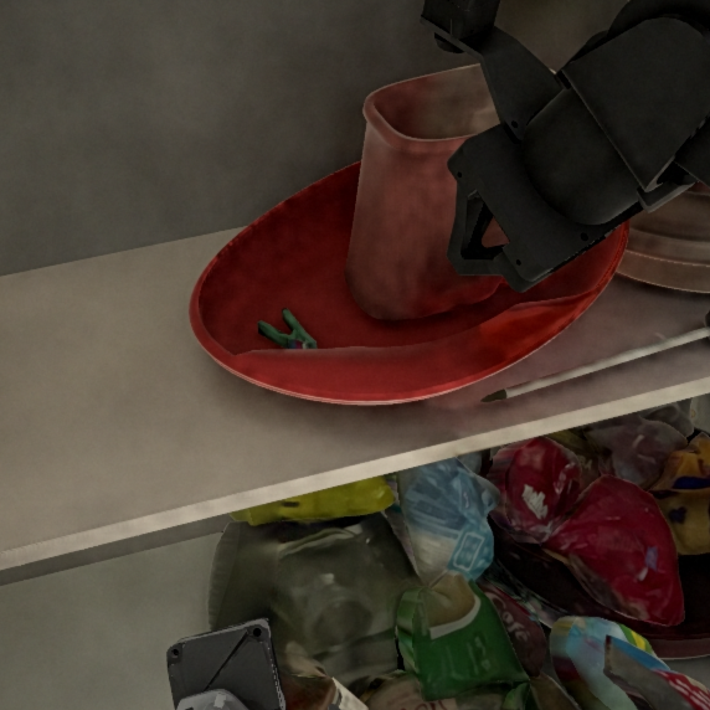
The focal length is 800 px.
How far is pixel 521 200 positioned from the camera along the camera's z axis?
339 millimetres

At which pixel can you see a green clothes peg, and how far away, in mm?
(303,343), 542 mm

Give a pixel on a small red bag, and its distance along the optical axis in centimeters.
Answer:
(538, 487), 77.4 centimeters

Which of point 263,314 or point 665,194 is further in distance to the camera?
point 263,314

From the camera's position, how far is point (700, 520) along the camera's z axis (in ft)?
2.618

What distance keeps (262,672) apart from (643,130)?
0.219 m

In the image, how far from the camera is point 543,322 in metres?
0.458

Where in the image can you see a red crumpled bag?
(613, 559)

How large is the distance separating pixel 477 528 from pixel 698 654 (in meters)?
0.220

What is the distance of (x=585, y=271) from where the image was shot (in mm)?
540

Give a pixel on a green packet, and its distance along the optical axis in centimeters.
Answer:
[448, 633], 68.2 centimeters

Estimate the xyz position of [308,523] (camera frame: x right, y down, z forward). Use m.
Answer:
(-0.045, 0.161, 0.766)

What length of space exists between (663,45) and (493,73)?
0.099 meters

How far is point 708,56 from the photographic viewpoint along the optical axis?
0.839ft

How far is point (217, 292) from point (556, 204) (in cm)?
33.4

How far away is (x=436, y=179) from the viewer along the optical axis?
507mm

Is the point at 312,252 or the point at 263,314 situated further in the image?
the point at 312,252

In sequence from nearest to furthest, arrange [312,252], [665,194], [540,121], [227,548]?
[665,194] → [540,121] → [312,252] → [227,548]

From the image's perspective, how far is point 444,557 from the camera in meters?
0.775

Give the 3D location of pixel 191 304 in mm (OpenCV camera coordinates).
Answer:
(-113, -35, 552)

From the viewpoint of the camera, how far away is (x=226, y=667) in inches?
7.74
